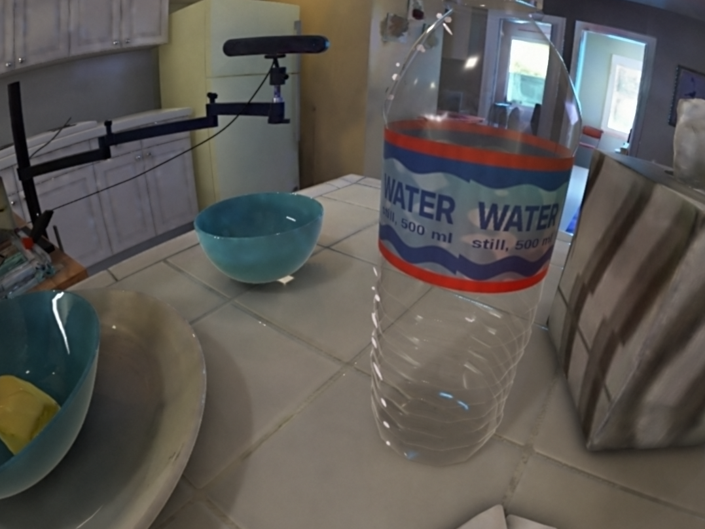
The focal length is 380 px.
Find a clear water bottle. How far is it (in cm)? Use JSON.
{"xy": [472, 152], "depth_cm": 8.9}
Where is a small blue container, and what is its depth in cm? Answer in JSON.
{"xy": [279, 228], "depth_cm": 32.8}
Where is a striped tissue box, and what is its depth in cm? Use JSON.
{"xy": [666, 361], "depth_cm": 13.5}
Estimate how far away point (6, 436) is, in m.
0.100
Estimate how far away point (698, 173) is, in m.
0.137
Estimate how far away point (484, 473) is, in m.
0.161
